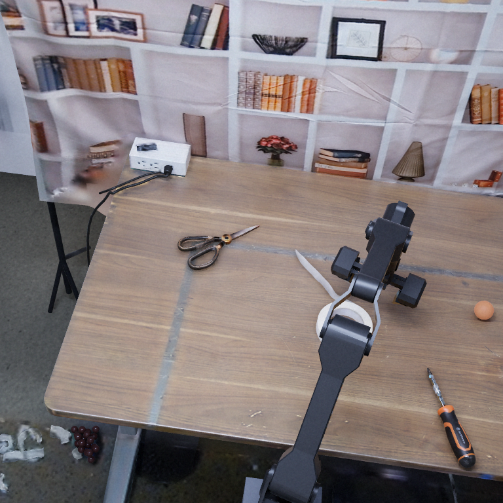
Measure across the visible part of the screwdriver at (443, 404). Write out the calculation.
Actual size ≈ 21.4 cm
Opposite edges: (427, 368), (470, 466)
Apparent size = √((470 - 427)² + (466 - 368)²) = 107 px
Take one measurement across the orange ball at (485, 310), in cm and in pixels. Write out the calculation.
Actual size ≈ 4.0 cm
Opposite edges: (474, 310), (493, 310)
Apparent size = 493 - 474 = 19 px
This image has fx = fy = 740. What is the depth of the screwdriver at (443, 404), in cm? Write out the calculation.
Depth = focal length × actual size / apparent size = 740 × 21.4 / 107 = 148.0 cm
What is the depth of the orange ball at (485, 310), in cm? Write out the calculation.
Depth = focal length × actual size / apparent size = 740 × 4.0 / 19 = 155.8 cm
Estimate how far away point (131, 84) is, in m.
1.688
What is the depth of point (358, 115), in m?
1.695
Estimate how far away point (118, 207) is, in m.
1.744
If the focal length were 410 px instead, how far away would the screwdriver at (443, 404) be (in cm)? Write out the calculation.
Depth = focal length × actual size / apparent size = 410 × 21.4 / 107 = 82.0 cm
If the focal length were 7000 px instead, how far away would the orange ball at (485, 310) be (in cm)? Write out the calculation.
Depth = focal length × actual size / apparent size = 7000 × 4.0 / 19 = 1473.7 cm
